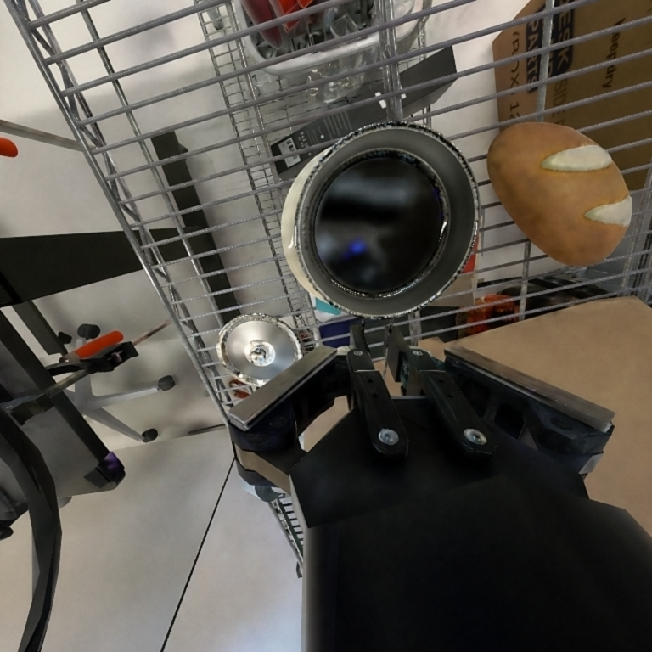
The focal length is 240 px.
Question: How far is the round metal container at pixel column 358, row 224 to the brown bread loaf at pixel column 573, row 214?
Options: 0.075m | 0.162m
Answer: 0.162m

Question: Which is at less depth: the brown bread loaf at pixel column 573, row 214 or the round metal container at pixel column 358, row 224?
Options: the round metal container | the brown bread loaf
Answer: the round metal container

Question: How far away does the spot at column 278, row 12 sit from the point where this was shot?
Options: 0.970m | 0.115m | 0.234m | 0.476m
Answer: 0.476m

Question: I'd like the distance from the camera to the spot at column 472, row 389.
Options: 0.120m | 0.045m | 0.073m | 0.027m
Answer: 0.120m

Question: How much further away from here is the spot at column 500, row 71 than the spot at column 442, row 584?
Options: 0.680m | 4.985m | 2.566m | 1.321m
Answer: 0.680m

Question: Quick check: how far is the spot at column 278, row 12 from the spot at column 500, row 71?
Options: 0.661m | 2.592m | 1.309m
Answer: 0.661m

